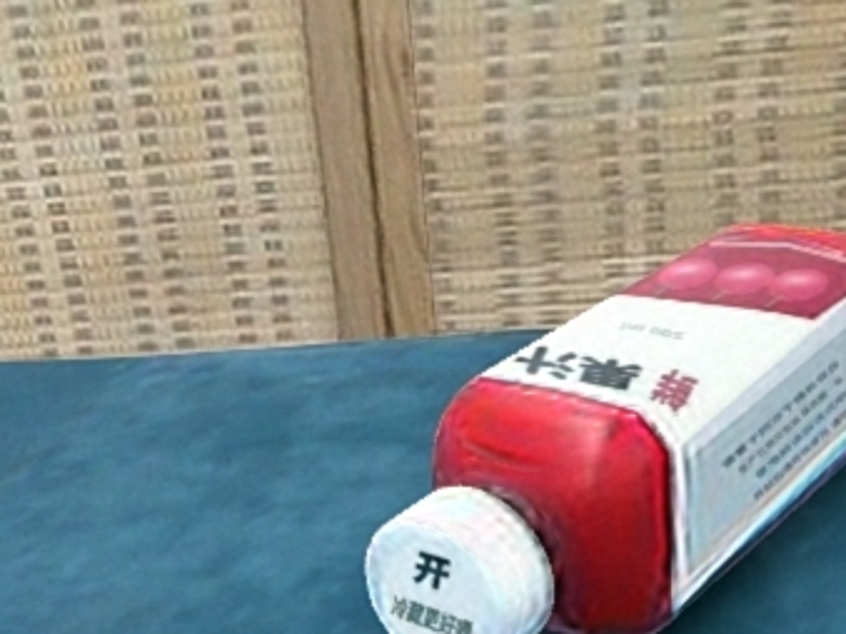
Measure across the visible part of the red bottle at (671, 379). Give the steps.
Actual span ~ 7.3 cm
Endpoints: (610, 297), (778, 521)
Span in pixels = sqrt((778 - 610)**2 + (521 - 297)**2) = 280 px
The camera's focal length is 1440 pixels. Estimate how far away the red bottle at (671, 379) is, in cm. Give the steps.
Depth = focal length * actual span / span in pixels = 1440 * 7.3 / 280 = 37.5 cm
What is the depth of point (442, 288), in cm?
88.6
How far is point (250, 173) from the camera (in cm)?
87.5
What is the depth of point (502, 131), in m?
0.832
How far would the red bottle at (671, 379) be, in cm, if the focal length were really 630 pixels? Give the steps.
Depth = focal length * actual span / span in pixels = 630 * 7.3 / 280 = 16.4 cm
